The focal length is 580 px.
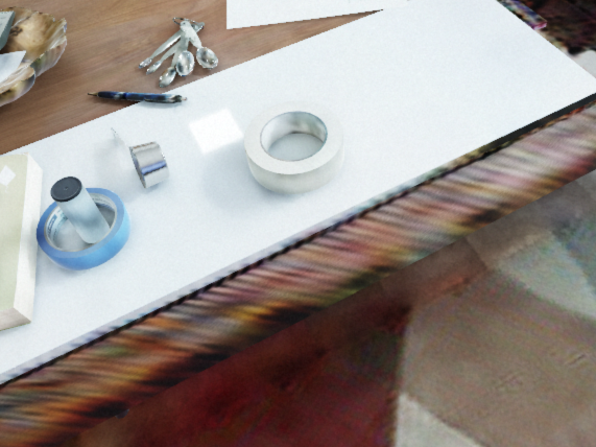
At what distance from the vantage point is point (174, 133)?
0.742m

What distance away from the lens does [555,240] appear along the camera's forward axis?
1055 mm

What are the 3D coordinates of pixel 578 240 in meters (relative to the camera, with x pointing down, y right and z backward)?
(0.031, 0.522, -1.050)

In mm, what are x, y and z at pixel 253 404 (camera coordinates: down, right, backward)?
(283, -68, -950)

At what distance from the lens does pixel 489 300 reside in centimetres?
100.4

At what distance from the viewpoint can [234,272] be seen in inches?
25.18

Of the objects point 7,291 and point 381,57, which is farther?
point 381,57

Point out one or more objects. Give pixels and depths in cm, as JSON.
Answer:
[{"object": "wooden dish", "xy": [43, 45], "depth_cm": 82.5}, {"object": "long white board", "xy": [435, 95], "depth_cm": 73.3}]

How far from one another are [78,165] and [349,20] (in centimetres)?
43.3

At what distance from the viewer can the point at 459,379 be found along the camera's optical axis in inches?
36.81

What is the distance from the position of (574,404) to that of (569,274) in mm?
231

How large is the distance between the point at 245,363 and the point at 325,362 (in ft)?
0.431

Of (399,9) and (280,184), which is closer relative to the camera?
(280,184)

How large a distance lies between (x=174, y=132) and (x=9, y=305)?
10.95 inches

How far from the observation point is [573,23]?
106.2 centimetres

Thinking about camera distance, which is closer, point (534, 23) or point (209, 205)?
point (209, 205)

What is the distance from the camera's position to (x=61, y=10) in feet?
3.024

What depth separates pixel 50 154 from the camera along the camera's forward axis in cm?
74.3
